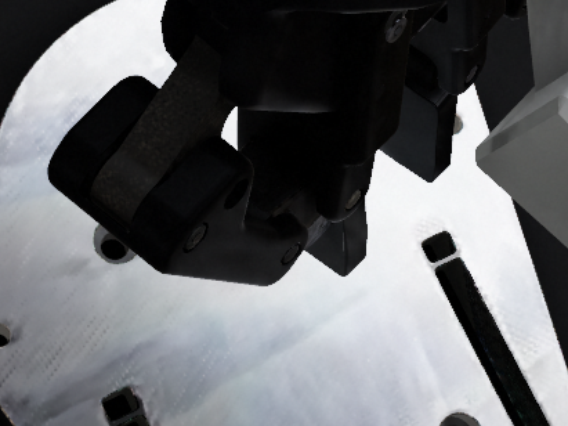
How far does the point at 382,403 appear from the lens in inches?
18.37

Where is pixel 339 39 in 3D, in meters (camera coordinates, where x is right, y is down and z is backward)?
(0.009, -0.028, -0.245)

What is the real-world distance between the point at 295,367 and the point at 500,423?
2.64 inches

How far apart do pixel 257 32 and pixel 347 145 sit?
5.0cm

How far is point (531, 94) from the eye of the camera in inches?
6.11

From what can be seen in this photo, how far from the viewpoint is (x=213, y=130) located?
0.244m

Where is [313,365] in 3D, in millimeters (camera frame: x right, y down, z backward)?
(9, 47, -465)

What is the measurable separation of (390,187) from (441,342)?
2.04 inches

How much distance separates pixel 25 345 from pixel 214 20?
0.242m

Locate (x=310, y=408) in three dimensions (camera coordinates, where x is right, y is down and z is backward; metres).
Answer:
(0.008, 0.060, -0.462)

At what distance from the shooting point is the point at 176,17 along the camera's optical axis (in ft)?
0.759

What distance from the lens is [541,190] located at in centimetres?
14.9

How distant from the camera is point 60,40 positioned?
47.3 centimetres

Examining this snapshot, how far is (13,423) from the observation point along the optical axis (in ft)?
1.457

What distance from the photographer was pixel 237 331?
0.463 m

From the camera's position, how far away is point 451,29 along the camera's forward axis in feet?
0.920

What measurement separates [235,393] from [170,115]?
0.759 ft
